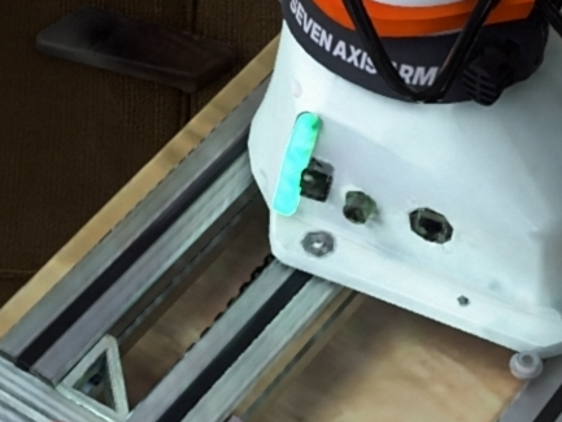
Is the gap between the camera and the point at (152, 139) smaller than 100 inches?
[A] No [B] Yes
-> B
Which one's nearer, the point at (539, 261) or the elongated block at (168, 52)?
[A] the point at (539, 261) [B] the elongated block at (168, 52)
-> A
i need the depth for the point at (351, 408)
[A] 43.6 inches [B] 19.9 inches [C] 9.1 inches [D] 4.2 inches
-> A
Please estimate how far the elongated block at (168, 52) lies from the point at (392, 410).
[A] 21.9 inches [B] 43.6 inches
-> A
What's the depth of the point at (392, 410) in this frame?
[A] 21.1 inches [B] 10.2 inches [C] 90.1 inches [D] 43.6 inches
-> D
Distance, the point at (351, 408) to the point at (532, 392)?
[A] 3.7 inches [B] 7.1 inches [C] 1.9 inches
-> A
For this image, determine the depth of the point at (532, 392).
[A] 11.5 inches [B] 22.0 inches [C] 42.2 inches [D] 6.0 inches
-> C
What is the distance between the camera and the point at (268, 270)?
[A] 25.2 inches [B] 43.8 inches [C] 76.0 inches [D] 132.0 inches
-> B
